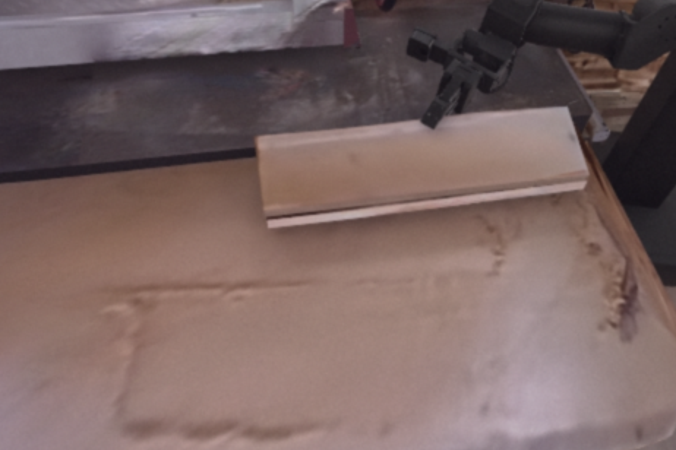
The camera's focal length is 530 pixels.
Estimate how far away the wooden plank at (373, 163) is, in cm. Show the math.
True size ≈ 53.2 cm
Opposite edges: (259, 176), (579, 140)
Apparent size = √((579 - 259)² + (176 - 140)²) = 322 px
Depth = focal length × true size / apparent size = 530 × 53.2 / 322 = 87.6 cm
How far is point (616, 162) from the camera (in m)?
1.658
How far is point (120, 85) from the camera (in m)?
1.043
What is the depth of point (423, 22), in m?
1.198
